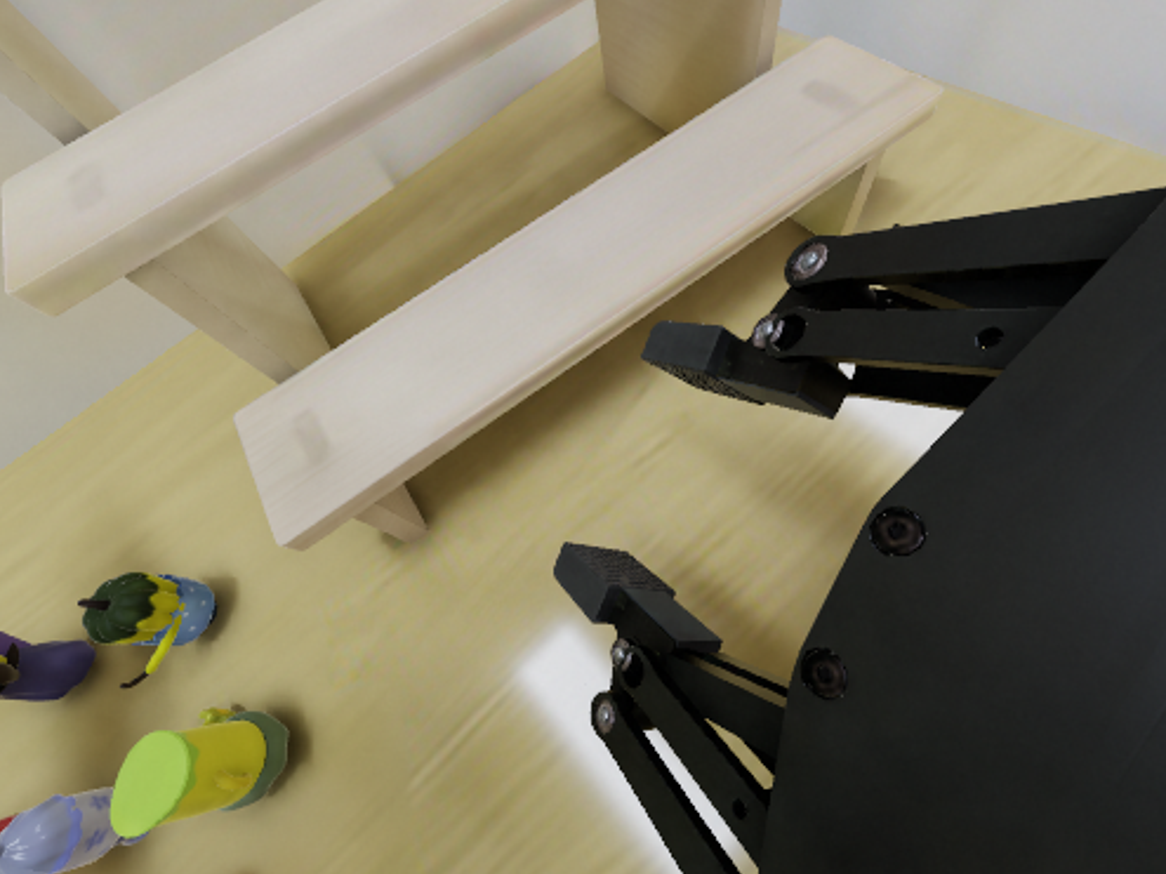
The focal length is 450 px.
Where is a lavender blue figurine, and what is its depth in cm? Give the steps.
Location: (36, 856)
Opposite edges: (46, 801), (75, 866)
Size in the image = sqrt((75 - 46)^2 + (866 - 801)^2) = 71 px
Actual size ≈ 2.4 cm
Distance = focal length * actual size / size in the image = 450 * 2.4 / 71 = 15.2 cm
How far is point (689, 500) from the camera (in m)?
0.183
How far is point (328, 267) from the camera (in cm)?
27.6
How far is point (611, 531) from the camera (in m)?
0.184
